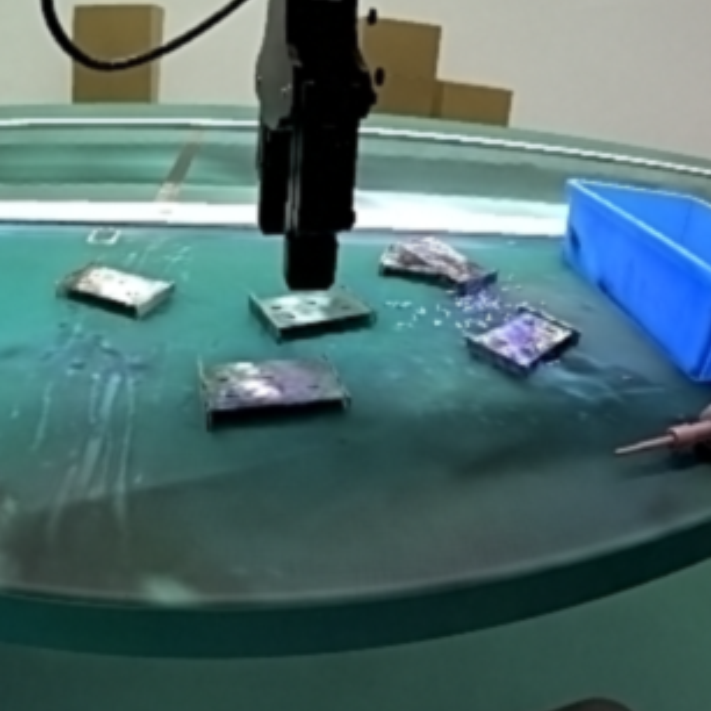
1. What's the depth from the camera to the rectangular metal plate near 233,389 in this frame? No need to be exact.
approx. 24 cm
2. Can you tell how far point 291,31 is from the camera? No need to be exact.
approx. 16 cm
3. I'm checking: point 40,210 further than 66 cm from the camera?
no
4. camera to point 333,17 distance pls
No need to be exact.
approx. 16 cm
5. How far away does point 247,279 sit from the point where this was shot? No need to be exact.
approx. 36 cm
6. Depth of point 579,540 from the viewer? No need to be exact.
approx. 19 cm
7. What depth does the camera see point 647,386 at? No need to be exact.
approx. 29 cm
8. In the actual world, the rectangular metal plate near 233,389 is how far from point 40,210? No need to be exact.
approx. 32 cm
